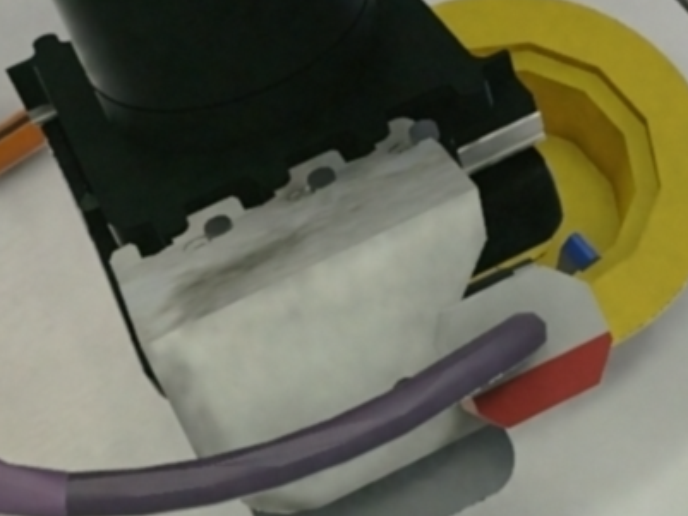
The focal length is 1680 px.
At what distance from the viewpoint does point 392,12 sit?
0.334m

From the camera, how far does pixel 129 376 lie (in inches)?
21.27

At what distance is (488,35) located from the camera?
0.506m

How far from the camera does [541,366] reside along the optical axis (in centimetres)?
24.3

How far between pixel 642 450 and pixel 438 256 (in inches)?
11.04

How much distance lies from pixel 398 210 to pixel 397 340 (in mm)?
22

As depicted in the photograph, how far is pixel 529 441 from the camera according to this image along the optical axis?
527mm

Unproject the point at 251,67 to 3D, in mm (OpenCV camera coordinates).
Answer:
(-16, -34, 304)

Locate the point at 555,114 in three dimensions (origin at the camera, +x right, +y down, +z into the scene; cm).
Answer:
(6.6, -4.5, 52.3)

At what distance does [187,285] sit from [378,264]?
0.034 meters

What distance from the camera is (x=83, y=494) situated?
0.218 m

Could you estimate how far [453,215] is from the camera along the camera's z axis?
10.35 inches

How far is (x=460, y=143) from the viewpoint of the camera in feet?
1.017

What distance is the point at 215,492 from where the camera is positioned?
21.8cm

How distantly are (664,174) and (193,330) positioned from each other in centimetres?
25.7

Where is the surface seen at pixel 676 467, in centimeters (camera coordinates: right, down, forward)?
(10.5, 6.6, 52.2)
